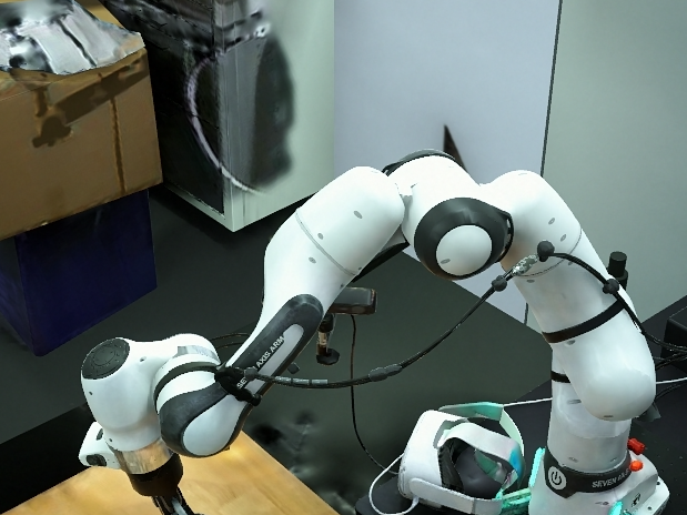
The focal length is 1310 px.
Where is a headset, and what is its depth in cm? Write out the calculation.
Location: (448, 434)
Edges: (405, 449), (524, 463)
Size in pixels = √((524 - 405)² + (463 - 449)²) = 120 px
Physical size ≈ 18.7 cm
Depth = focal length · physical size / size in pixels = 1310 · 18.7 / 120 = 204.1 cm
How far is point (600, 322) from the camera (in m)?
1.690
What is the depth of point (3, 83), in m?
3.184
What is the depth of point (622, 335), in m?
1.695
